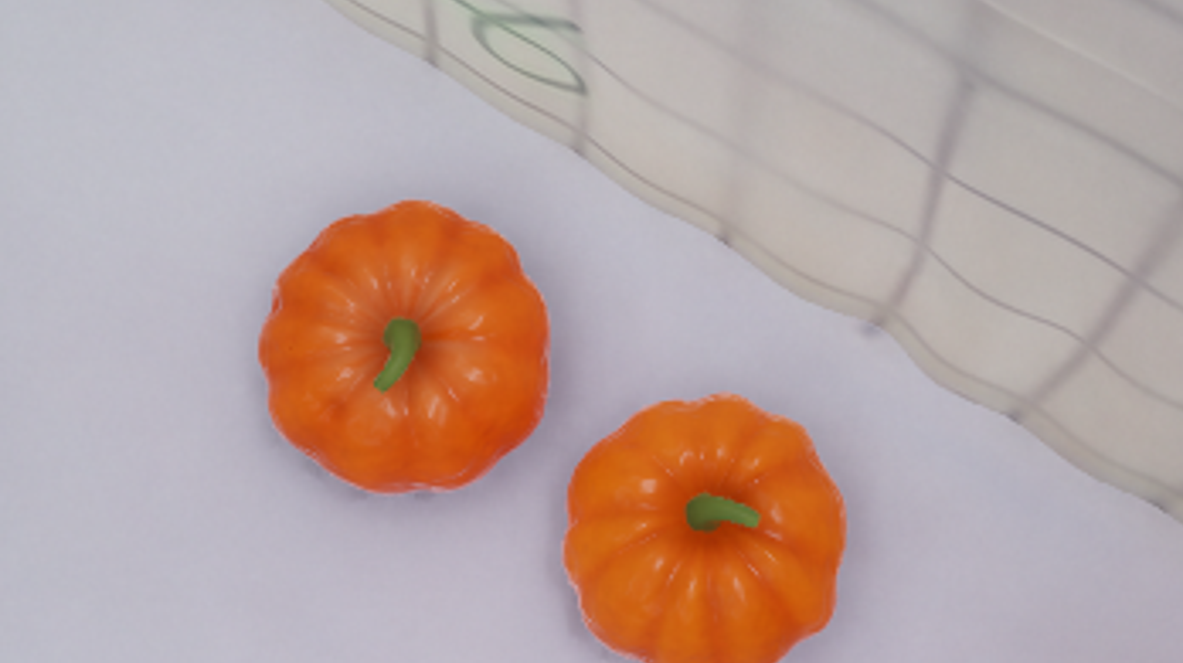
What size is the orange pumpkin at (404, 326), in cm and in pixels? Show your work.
Physical span ≈ 8.4 cm
Endpoints: (404, 201), (404, 493)
Span in the image = 493 - 201 = 292 px
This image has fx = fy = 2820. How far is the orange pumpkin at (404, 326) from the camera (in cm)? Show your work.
Distance from the camera = focal length × physical span / span in the image = 2820 × 8.4 / 292 = 81.1 cm
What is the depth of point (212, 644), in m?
0.83
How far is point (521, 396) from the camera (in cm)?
80.8
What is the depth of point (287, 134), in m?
0.86
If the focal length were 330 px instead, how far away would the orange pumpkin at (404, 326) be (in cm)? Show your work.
Distance from the camera = focal length × physical span / span in the image = 330 × 8.4 / 292 = 9.5 cm
